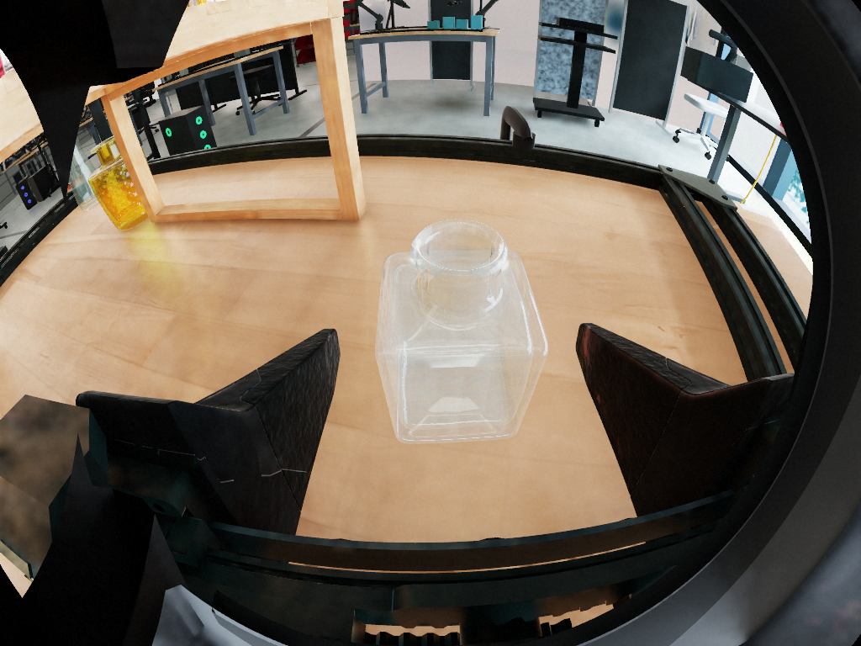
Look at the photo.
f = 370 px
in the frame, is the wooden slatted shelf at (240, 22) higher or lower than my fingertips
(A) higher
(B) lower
(A)
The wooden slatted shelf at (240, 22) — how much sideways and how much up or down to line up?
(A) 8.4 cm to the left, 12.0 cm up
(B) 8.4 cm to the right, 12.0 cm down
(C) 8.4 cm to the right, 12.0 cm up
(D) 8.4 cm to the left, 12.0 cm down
(A)
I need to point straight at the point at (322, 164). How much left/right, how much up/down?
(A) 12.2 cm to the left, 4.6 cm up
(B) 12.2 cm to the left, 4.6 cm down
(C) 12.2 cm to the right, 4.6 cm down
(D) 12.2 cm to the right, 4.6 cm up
(A)
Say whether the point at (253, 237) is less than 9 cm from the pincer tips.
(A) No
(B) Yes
(A)
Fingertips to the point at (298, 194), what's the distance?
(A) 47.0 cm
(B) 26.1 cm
(B)
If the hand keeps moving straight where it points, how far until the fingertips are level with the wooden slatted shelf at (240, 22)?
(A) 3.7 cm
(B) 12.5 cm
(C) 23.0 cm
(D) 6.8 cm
(A)
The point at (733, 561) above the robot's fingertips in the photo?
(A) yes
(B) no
(B)
